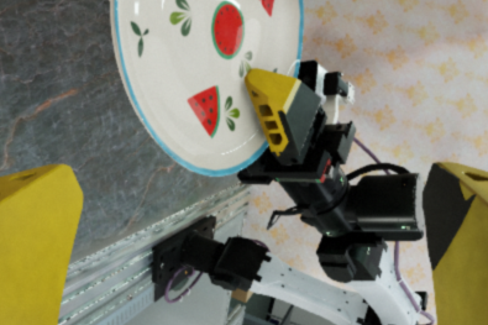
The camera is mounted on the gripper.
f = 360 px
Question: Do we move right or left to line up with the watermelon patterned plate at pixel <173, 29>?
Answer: left

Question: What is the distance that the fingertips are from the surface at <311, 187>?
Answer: approx. 0.230 m

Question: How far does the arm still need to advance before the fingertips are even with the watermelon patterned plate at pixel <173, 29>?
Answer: approx. 0.120 m

